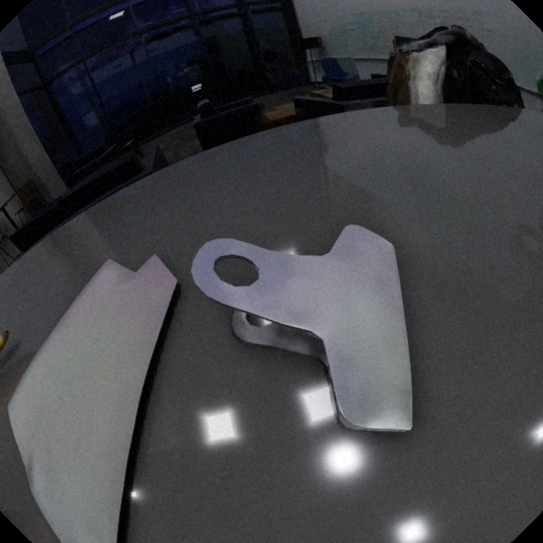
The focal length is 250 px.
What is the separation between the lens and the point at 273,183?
19.4cm

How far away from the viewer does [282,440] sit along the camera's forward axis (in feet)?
0.25

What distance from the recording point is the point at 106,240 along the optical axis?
208 mm

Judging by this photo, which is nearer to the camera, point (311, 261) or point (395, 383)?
point (395, 383)

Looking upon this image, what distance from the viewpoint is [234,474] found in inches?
2.70

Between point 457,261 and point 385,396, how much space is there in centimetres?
8.8

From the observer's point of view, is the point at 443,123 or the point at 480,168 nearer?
the point at 480,168

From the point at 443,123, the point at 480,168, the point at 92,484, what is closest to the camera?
the point at 92,484

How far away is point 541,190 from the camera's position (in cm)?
12.1

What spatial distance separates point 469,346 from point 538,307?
0.05m

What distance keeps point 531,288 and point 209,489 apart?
6.93 inches

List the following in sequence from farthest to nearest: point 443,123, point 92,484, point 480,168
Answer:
point 443,123 > point 480,168 > point 92,484

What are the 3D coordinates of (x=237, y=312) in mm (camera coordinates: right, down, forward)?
(-16, 19, 113)

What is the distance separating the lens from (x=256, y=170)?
0.22m

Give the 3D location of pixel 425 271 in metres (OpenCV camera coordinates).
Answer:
(0.076, 0.000, 0.107)

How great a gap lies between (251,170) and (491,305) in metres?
0.21

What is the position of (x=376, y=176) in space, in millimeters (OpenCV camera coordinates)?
(81, -73, 171)

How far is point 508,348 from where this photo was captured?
69 millimetres

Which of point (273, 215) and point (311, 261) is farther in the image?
point (273, 215)

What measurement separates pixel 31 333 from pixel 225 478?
0.22m

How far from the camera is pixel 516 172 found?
5.64 inches

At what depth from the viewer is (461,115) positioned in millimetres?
259

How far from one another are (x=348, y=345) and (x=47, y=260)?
0.36 meters
